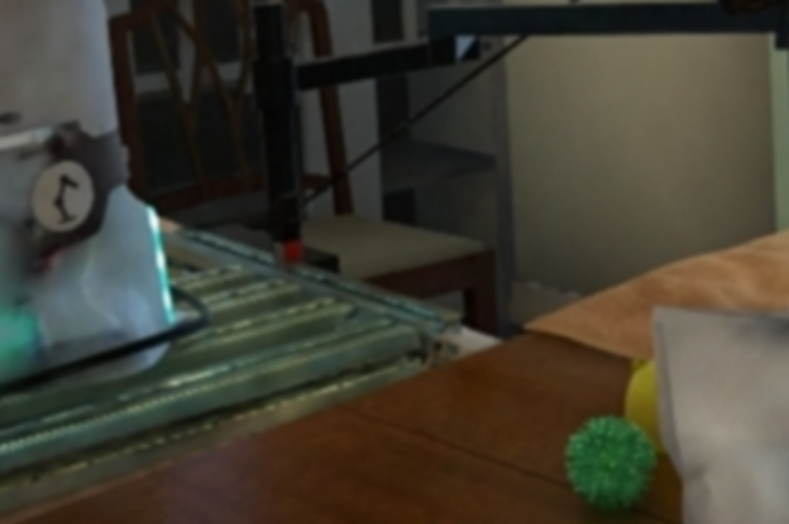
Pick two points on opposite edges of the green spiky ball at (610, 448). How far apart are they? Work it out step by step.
True size ≈ 4.0 cm
Edge pixels: (610, 415), (610, 509)
Size in pixels = 509 - 415 = 94 px
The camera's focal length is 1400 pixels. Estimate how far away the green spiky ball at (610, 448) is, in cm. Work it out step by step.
Depth = focal length · true size / size in pixels = 1400 · 4.0 / 94 = 59.6 cm
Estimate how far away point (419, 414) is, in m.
0.736
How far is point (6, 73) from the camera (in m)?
0.770
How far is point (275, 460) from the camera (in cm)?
68.7
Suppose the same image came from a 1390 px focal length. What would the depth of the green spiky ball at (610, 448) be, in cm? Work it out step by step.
Depth = focal length · true size / size in pixels = 1390 · 4.0 / 94 = 59.1 cm
